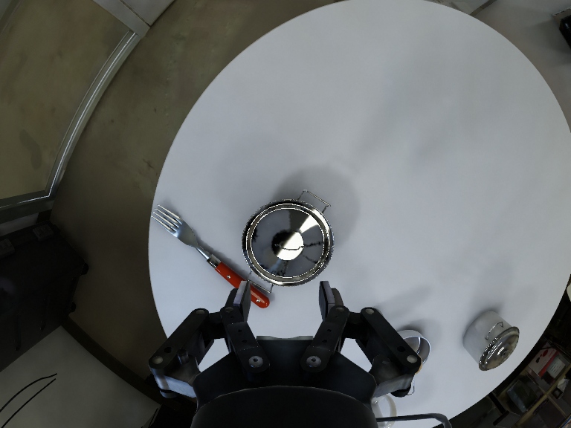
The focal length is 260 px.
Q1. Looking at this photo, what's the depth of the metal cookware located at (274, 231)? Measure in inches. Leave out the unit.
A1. 10.8

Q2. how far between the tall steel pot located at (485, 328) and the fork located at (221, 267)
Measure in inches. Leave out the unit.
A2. 17.3

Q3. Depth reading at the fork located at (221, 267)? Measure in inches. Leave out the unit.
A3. 12.3

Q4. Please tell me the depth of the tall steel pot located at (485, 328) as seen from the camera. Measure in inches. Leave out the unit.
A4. 12.4

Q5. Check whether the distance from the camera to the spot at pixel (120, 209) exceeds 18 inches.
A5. Yep.

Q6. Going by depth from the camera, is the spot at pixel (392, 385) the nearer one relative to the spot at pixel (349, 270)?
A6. Yep.

